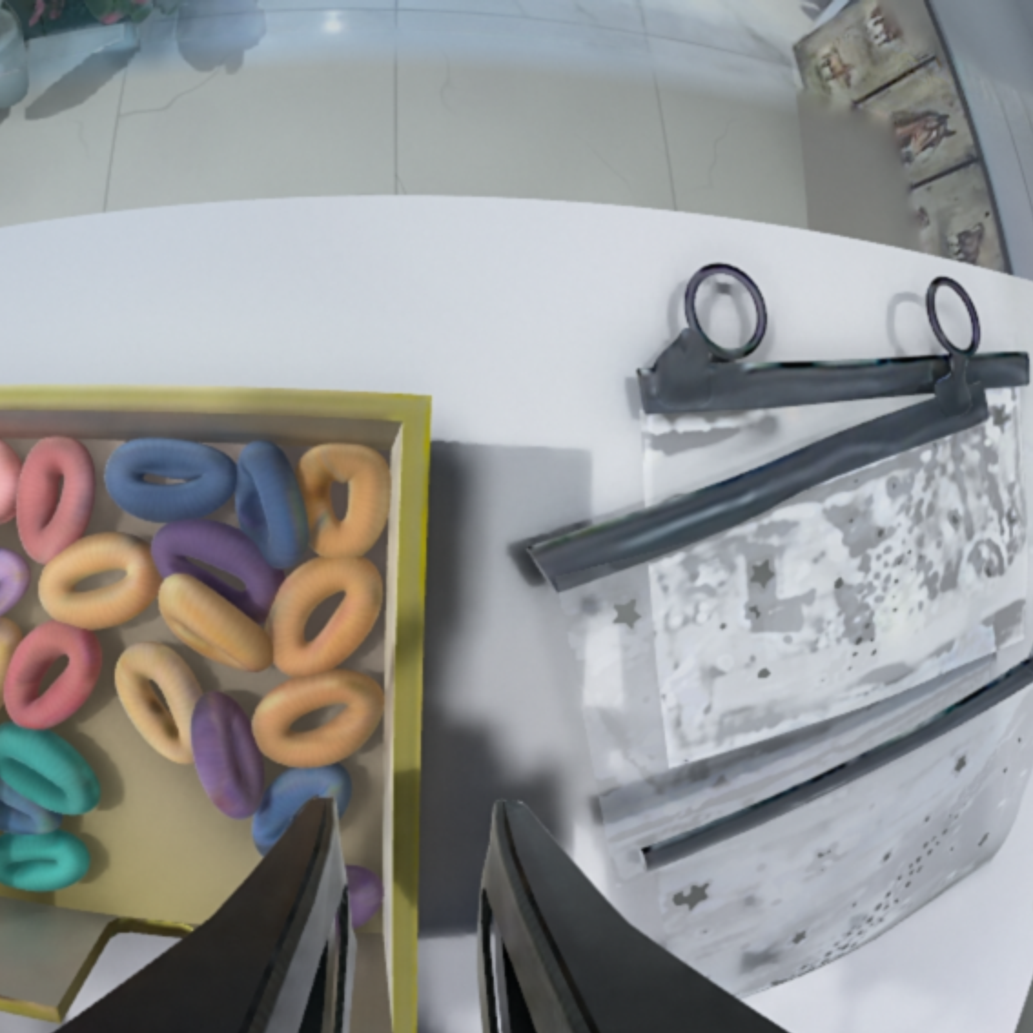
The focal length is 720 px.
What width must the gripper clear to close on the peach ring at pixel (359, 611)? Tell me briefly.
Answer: Approximately 1.9 cm.
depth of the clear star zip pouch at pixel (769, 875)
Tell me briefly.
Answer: Roughly 13.7 cm from the viewpoint.
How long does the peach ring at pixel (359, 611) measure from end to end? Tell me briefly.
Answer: Around 2.7 cm long.
